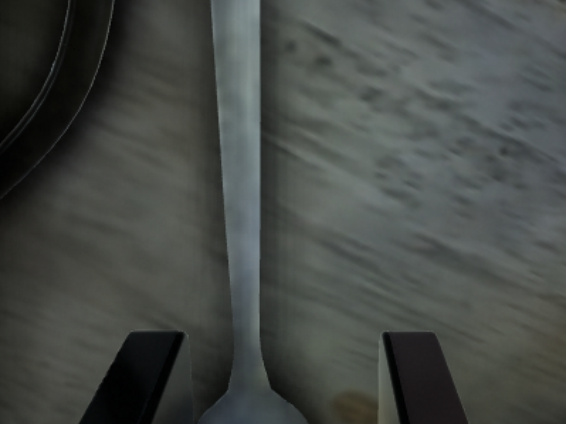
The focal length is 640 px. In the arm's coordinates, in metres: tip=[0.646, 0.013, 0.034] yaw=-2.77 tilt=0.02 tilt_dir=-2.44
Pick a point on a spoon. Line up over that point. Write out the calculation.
Spoon: pixel (236, 75)
Going straight down, the gripper lands at: (288, 273)
Error right in the image ~ -0.008 m
Error up in the image ~ 0.037 m
Image right, in the arm's axes = (cos(yaw), sin(yaw)) = (cos(-2.77), sin(-2.77)) = (-0.932, -0.363)
Image up, in the arm's axes = (-sin(yaw), cos(yaw)) = (0.363, -0.932)
Move = error right * image right + error up * image up = -0.008 * (-0.932, -0.363) + 0.037 * (0.363, -0.932) = (0.021, -0.032) m
Goal = tip + move = (0.646, 0.013) + (0.021, -0.032) = (0.667, -0.019) m
Length of the move = sqrt(0.021**2 + (-0.032)**2) = 0.038 m
Already lined up (within 0.02 m)? 0.038 >= 0.02, so no
